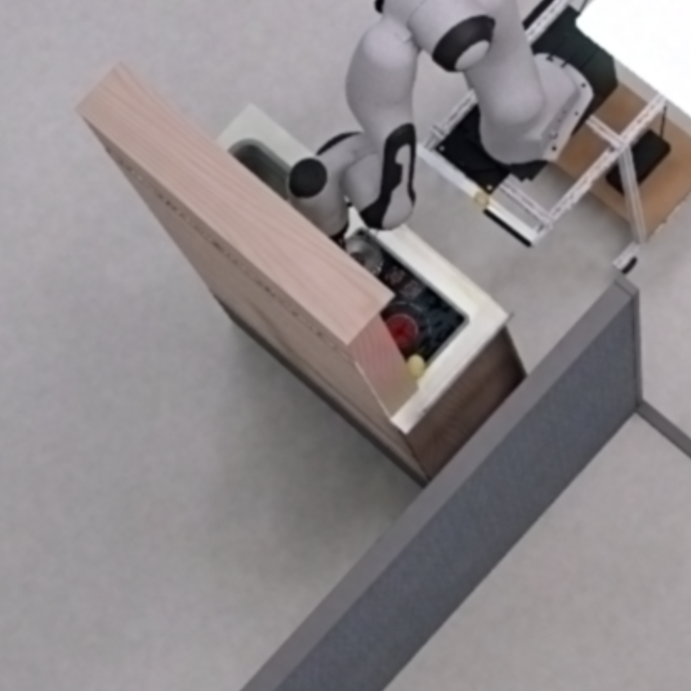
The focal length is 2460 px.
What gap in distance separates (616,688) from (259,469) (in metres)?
0.87

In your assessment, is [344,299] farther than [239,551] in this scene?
No

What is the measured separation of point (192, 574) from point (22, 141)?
1.07 meters

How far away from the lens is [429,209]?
206.78 inches

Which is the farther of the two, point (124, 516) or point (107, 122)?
point (124, 516)

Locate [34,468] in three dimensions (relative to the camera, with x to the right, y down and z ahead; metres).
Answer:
(-0.664, 0.262, 5.243)

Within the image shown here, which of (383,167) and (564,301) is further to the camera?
(564,301)

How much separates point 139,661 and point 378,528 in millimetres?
566

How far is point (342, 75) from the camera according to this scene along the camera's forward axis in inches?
211.64

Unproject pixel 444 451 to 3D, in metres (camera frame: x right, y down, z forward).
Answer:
(0.193, 0.206, 4.773)

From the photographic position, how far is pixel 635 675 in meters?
4.90

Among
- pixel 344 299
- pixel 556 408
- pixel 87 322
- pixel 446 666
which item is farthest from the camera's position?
pixel 87 322

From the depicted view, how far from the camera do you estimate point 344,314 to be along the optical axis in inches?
155.67

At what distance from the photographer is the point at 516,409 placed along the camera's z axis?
13.625 ft

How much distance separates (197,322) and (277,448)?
0.34m

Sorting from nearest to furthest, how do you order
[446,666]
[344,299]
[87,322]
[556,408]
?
[344,299] → [556,408] → [446,666] → [87,322]

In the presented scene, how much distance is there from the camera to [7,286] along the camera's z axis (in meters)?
5.37

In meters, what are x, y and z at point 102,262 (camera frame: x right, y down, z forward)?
(-0.529, -0.180, 5.350)

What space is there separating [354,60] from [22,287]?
5.388 ft

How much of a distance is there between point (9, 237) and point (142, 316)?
0.36 m

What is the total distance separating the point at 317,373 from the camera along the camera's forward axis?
4718 mm

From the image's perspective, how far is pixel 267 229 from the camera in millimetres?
4019

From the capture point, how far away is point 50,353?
531.1 centimetres
